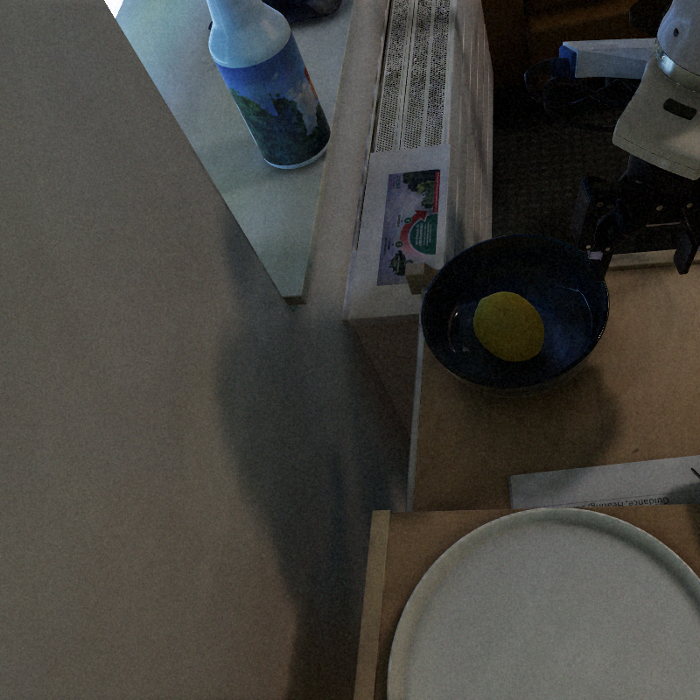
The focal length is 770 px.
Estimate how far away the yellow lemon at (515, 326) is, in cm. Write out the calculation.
Actual span ≈ 6.9 cm
Endpoints: (473, 326), (543, 326)
Span in pixels = 543 - 473 = 70 px
Depth = focal length * actual span / span in pixels = 770 * 6.9 / 70 = 75.9 cm
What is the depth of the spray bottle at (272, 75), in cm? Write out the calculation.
Actual span ≈ 8.5 cm
Endpoints: (230, 93), (304, 63)
Span in pixels = sqrt((304 - 230)^2 + (93 - 63)^2) = 80 px
Depth = focal length * actual span / span in pixels = 770 * 8.5 / 80 = 81.8 cm
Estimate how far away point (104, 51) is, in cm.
51.5
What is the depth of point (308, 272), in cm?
81.8
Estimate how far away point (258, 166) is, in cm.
91.4
